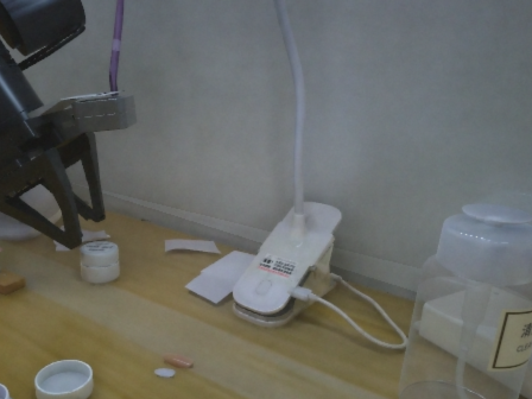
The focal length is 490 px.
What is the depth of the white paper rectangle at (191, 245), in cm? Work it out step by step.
Physical size ≈ 5.4 cm
Edge pixels: (165, 244), (217, 247)
Size in the image = √((217 − 165)² + (247 − 244)²) = 52 px
Distance = focal length × physical size ÷ size in the image = 490 × 5.4 ÷ 52 = 50.9 cm
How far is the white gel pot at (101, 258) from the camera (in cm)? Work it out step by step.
Physical size ≈ 3.4 cm
Edge pixels: (79, 254), (118, 254)
Size in the image = 118 − 79 = 39 px
Distance = focal length × physical size ÷ size in the image = 490 × 3.4 ÷ 39 = 42.7 cm
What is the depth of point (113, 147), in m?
0.606
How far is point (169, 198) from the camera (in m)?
0.569
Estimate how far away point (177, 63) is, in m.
0.516
